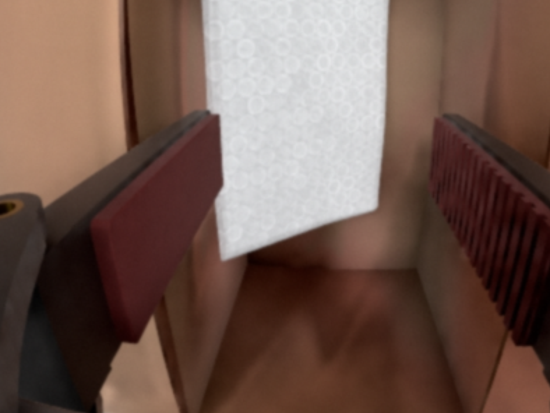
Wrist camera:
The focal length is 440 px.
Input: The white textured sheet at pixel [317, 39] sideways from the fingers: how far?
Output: left 0.3 cm
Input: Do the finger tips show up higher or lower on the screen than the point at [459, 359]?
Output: higher
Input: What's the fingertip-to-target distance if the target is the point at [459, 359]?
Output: 10.8 cm
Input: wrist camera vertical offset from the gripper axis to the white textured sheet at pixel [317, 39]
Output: up 2.7 cm
